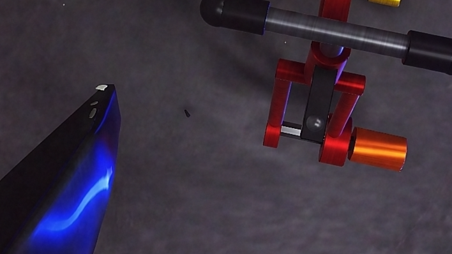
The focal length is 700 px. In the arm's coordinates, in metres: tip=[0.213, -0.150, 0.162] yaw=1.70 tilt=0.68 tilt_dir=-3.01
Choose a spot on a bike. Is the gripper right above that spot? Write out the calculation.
Bike: pixel (251, 15)
Going straight down, the gripper lands at: (289, 87)
Gap right in the picture ≈ -0.010 m
Gap up in the picture ≈ 0.022 m
Picture right, in the arm's axes = (cos(yaw), sin(yaw)) = (cos(1.70), sin(1.70)) = (-0.129, 0.992)
Picture up, in the arm's axes = (-sin(yaw), cos(yaw)) = (-0.992, -0.129)
Move = gap right × picture right + gap up × picture up = -0.010 × (-0.129, 0.992) + 0.022 × (-0.992, -0.129) = (-0.021, -0.013) m
Target = tip + move = (0.213, -0.150) + (-0.021, -0.013) = (0.192, -0.163) m
Distance to move = √((-0.021)² + (-0.013)²) = 0.025 m
Lined up (within 0.02 m)? 0.025 ≥ 0.02, so no
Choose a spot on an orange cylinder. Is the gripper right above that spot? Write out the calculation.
Orange cylinder: pixel (389, 157)
Going straight down, the gripper lands at: (289, 87)
Gap right in the picture ≈ 0.041 m
Gap up in the picture ≈ -0.031 m
Picture right, in the arm's axes = (cos(yaw), sin(yaw)) = (cos(1.70), sin(1.70)) = (-0.129, 0.992)
Picture up, in the arm's axes = (-sin(yaw), cos(yaw)) = (-0.992, -0.129)
Move = gap right × picture right + gap up × picture up = 0.041 × (-0.129, 0.992) + (-0.031) × (-0.992, -0.129) = (0.025, 0.045) m
Target = tip + move = (0.213, -0.150) + (0.025, 0.045) = (0.238, -0.105) m
Distance to move = √(0.025² + 0.045²) = 0.051 m
Lined up (within 0.02 m)? 0.051 ≥ 0.02, so no
